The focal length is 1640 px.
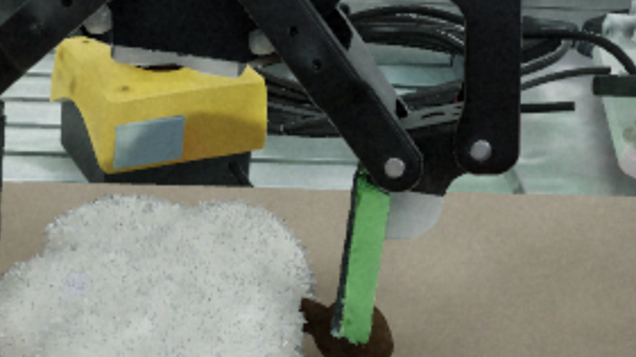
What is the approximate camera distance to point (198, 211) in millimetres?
419

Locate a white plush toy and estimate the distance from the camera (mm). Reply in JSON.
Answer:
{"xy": [89, 355], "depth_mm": 362}

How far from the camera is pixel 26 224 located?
1.539 ft

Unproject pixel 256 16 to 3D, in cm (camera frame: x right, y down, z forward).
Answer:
(-1.3, -3.5, 35.8)

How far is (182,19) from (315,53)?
1.23 inches

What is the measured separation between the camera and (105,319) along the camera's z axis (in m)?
0.37

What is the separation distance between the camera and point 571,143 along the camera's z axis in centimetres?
85.6

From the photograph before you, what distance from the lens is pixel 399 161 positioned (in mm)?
369

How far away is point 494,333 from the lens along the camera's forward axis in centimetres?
44.8

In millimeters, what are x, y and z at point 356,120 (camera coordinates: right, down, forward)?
(8, -13, 367)

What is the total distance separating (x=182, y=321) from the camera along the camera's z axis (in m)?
0.37

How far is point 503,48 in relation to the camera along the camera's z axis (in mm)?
359
